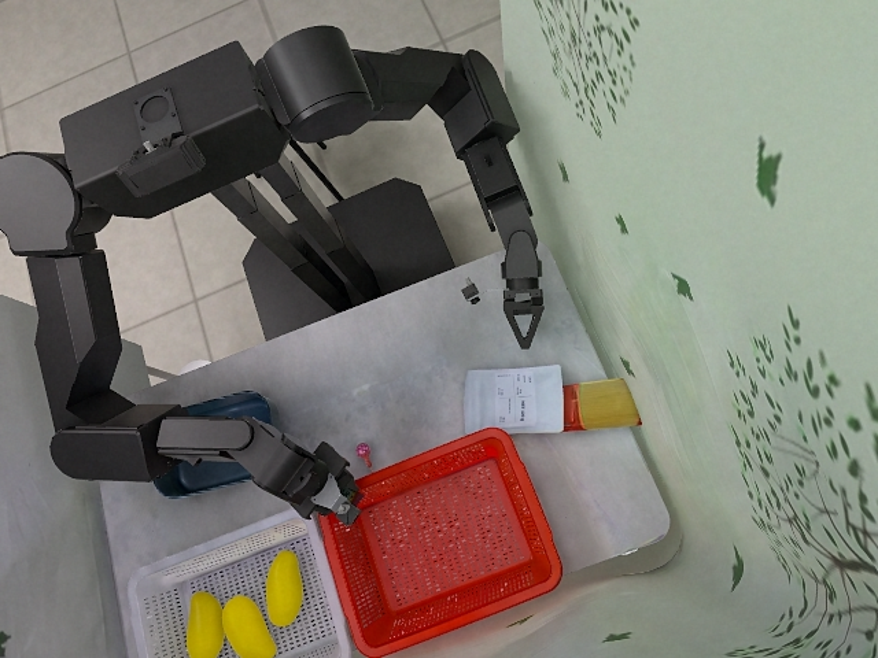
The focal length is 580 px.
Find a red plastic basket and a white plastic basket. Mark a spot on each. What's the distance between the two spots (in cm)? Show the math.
Red plastic basket: at (541, 566), depth ≈ 94.5 cm
White plastic basket: at (151, 583), depth ≈ 101.1 cm
Offset across the image ≈ 67.1 cm
Depth offset = 101.1 − 94.5 = 6.6 cm
Straight-line distance = √(offset across the image² + depth offset²) = √(67.1² + 6.6²) = 67.4 cm
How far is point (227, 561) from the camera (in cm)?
106.4
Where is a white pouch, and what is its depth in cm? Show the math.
Pixel: (531, 403)
Edges: (463, 401), (563, 398)
Size in the image = √((563 − 463)² + (401 − 398)²) = 100 px
Physical size ≈ 18.3 cm
Depth = focal length × physical size ÷ size in the image = 580 × 18.3 ÷ 100 = 106.1 cm
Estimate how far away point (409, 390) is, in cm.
111.3
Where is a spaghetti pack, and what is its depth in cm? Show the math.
Pixel: (612, 394)
Edges: (563, 407), (634, 401)
Size in the image = √((634 − 563)² + (407 − 401)²) = 71 px
Physical size ≈ 12.3 cm
Depth = focal length × physical size ÷ size in the image = 580 × 12.3 ÷ 71 = 100.5 cm
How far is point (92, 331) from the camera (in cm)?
82.0
